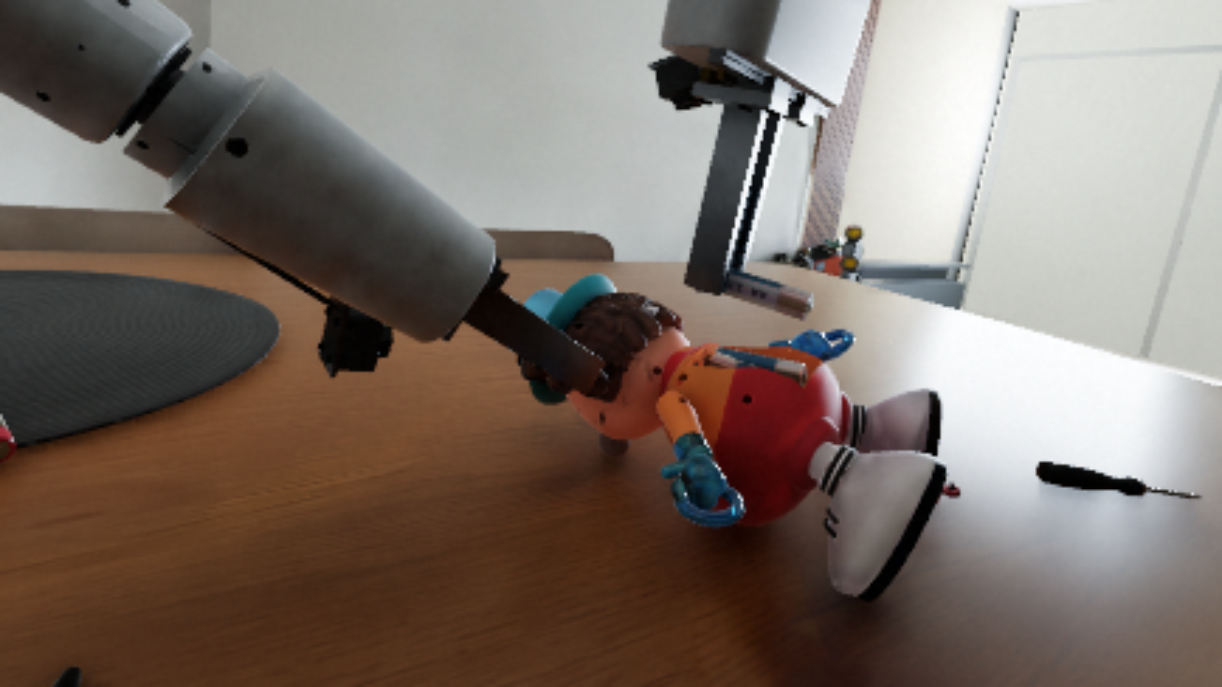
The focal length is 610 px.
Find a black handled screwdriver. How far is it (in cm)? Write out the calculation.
Position in the image: (1068, 471)
Opposite edges: (1036, 470), (1202, 497)
Size in pixels = √((1202 - 1036)² + (497 - 470)²) = 168 px
Physical size ≈ 11.1 cm
Depth = focal length × physical size / size in pixels = 610 × 11.1 / 168 = 40.3 cm
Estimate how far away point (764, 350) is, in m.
0.341
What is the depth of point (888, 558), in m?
0.245
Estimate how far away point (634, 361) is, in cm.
32.7
